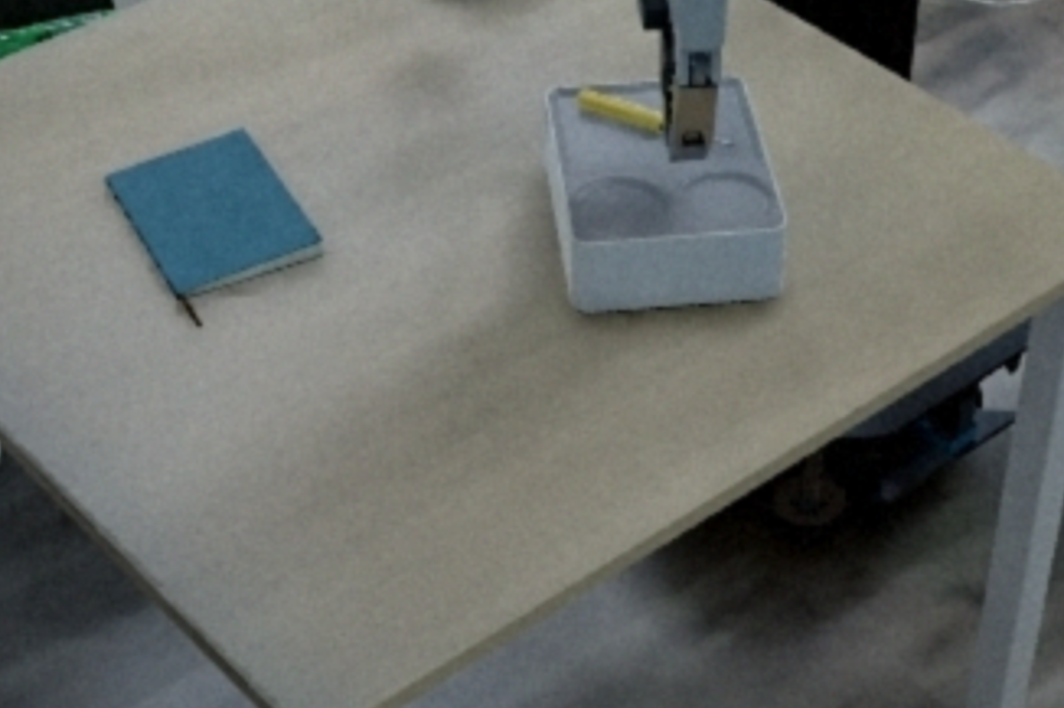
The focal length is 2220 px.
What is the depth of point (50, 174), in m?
2.253
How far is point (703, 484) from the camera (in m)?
1.916
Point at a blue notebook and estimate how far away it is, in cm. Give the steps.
Location: (207, 246)
Opposite edges: (150, 254), (280, 176)
Apparent size = sqrt((280 - 150)^2 + (254 - 176)^2) = 152 px
Physical size ≈ 15.8 cm
Distance = focal length * physical size / apparent size = 2220 * 15.8 / 152 = 230.8 cm
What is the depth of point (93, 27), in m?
2.458
